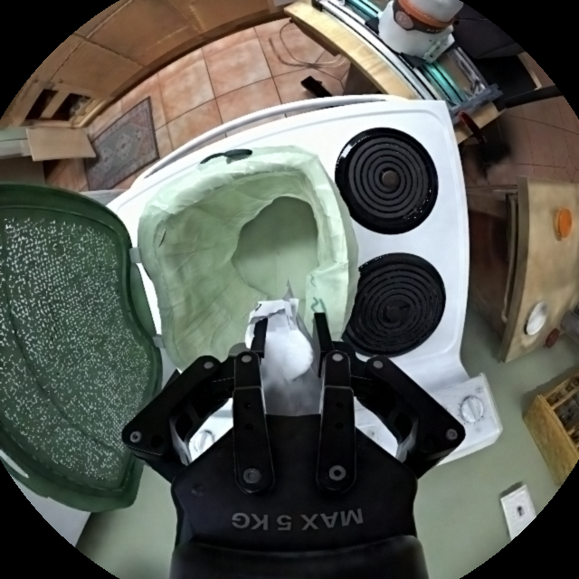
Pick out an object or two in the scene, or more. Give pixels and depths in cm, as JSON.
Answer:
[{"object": "green lidded bin", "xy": [63, 204], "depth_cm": 10.4}, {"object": "small white dish", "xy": [536, 314], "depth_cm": 38.7}, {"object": "stove knob", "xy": [475, 409], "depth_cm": 28.9}]

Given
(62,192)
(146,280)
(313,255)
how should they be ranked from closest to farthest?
(62,192) → (313,255) → (146,280)

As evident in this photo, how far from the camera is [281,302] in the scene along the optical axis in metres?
0.13

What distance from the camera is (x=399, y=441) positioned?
0.08 m

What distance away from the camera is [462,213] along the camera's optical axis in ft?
1.10

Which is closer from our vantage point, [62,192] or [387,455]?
[387,455]

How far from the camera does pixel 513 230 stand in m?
0.38

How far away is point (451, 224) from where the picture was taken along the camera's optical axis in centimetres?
35.3

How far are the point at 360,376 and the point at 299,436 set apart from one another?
1.68 inches

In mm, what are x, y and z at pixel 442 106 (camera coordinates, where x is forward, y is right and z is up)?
(257, 277, 331)

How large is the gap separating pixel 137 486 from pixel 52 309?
18.7 cm

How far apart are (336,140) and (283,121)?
0.310 feet

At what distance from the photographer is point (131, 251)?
7.56 inches

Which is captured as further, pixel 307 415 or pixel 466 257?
pixel 466 257

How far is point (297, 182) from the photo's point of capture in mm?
219

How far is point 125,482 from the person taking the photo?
0.417 feet

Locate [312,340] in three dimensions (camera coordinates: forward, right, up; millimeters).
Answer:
(145, 15, -33)

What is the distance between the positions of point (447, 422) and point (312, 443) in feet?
0.17
